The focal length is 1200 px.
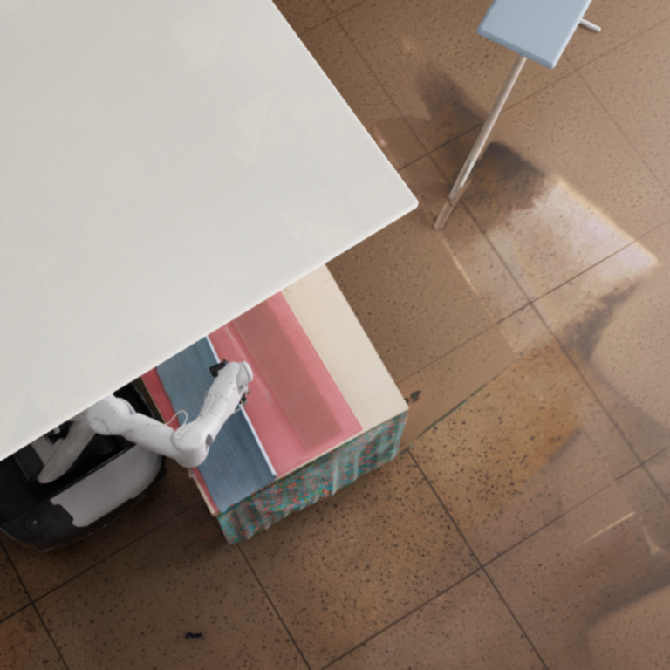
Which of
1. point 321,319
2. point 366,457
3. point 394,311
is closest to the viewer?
point 321,319

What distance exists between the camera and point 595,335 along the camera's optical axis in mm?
5238

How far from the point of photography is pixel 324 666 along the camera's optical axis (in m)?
4.811

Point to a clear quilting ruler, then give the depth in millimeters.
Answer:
(293,391), 4357 millimeters

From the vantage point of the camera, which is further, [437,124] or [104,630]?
[437,124]

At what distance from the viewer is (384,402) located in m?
4.356

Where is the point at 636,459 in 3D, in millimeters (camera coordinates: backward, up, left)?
(-5079, -525, -1273)

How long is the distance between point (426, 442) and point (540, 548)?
2.099 ft

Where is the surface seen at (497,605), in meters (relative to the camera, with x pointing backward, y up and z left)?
(-4.893, -1.098, -0.662)

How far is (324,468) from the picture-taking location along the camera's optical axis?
4.452m

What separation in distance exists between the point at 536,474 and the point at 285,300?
54.58 inches

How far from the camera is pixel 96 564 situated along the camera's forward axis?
492.0 centimetres

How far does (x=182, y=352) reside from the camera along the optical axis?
439.3 centimetres

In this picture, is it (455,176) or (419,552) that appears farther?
(455,176)

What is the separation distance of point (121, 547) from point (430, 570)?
1.271m

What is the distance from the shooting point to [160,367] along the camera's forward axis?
172.19 inches

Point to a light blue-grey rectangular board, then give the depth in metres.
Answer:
(540,41), 4.701 metres

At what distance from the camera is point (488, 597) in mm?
4902

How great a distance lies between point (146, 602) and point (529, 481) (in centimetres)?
166.0
